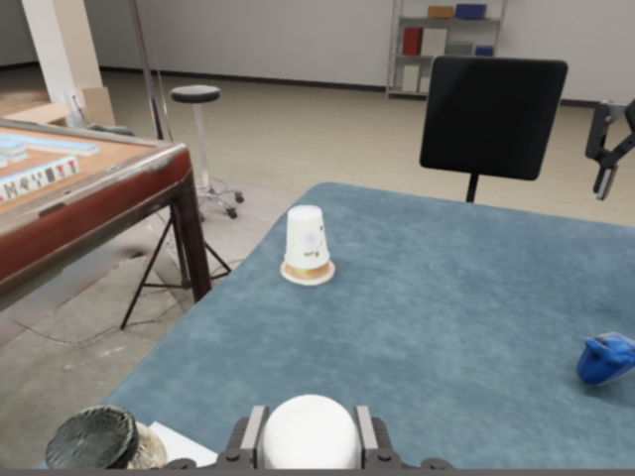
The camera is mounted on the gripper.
[request] Okay, the small blue container at pixel 617,356 versus the point at 526,369: which one's closer to the camera?
A) the point at 526,369
B) the small blue container at pixel 617,356
[reply] B
[request] Need depth of the point at 36,156 from the camera.
A) 255.6 centimetres
B) 122.1 centimetres
[reply] B
[request] How much larger is the depth of the point at 533,118 than that of the point at 202,316?
A) 85.0 centimetres
B) 184.4 centimetres
[reply] A
